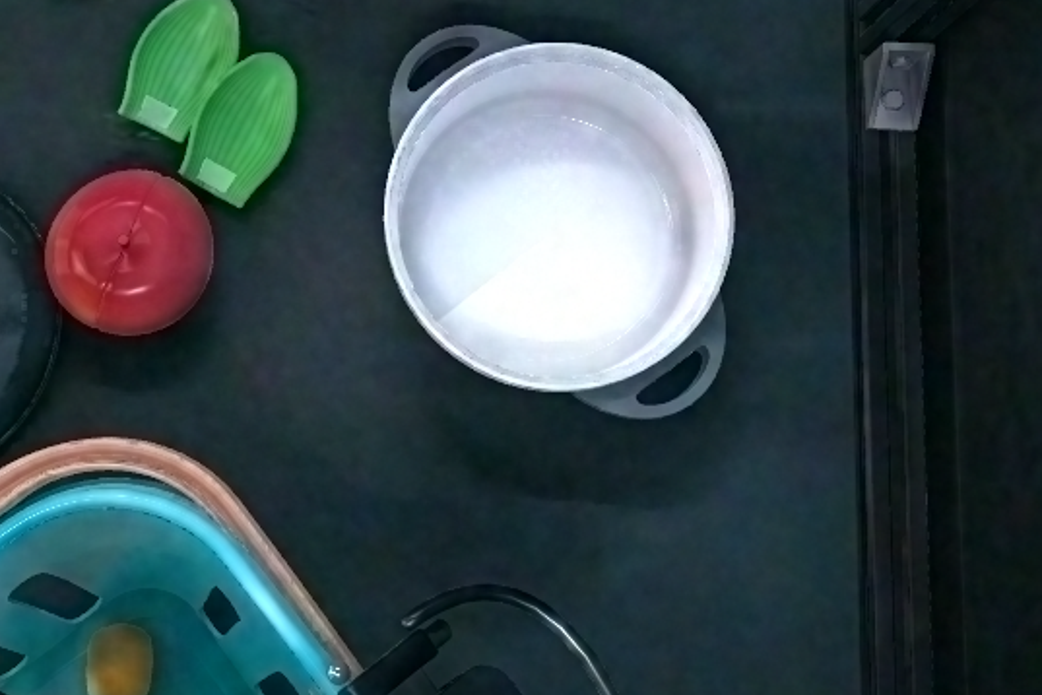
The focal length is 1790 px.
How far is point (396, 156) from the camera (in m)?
0.590
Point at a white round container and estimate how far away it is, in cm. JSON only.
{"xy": [606, 171], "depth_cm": 65.1}
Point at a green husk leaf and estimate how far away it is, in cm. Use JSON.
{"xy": [222, 136], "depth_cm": 63.7}
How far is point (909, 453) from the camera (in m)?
0.623
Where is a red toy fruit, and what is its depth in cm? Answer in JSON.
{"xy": [146, 263], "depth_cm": 59.1}
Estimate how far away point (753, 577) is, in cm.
62.7
